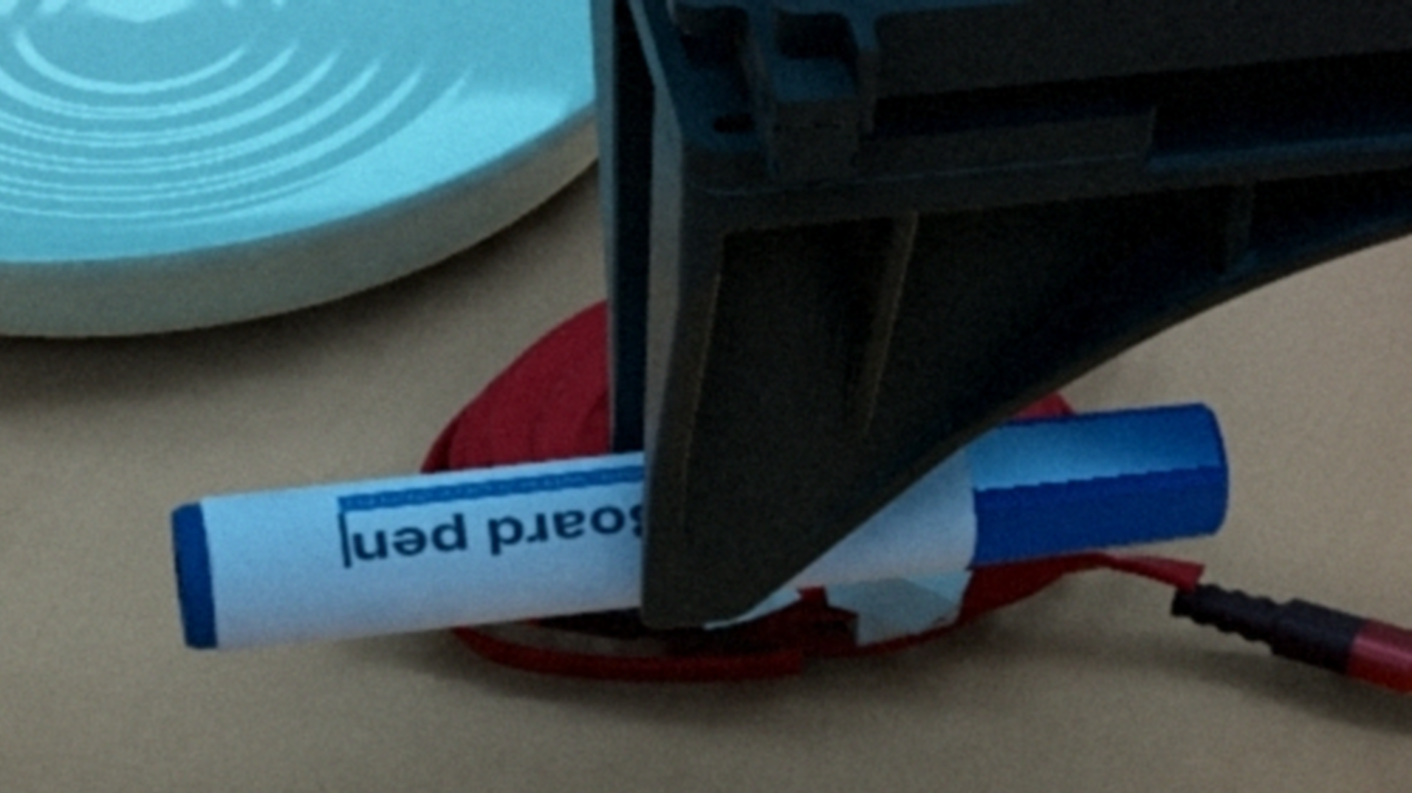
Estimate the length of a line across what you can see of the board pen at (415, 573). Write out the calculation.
Real span ≈ 1.8 cm
Edge pixels: (405, 476), (421, 629)
Span in the image = sqrt((421 - 405)^2 + (629 - 476)^2) = 154 px
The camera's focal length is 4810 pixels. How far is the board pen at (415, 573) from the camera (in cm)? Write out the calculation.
Depth = focal length * real span / span in the image = 4810 * 1.8 / 154 = 56.2 cm
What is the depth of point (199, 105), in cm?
73.1
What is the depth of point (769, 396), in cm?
54.5
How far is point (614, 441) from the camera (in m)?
0.577
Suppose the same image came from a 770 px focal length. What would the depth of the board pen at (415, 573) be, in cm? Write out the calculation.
Depth = focal length * real span / span in the image = 770 * 1.8 / 154 = 9.0 cm
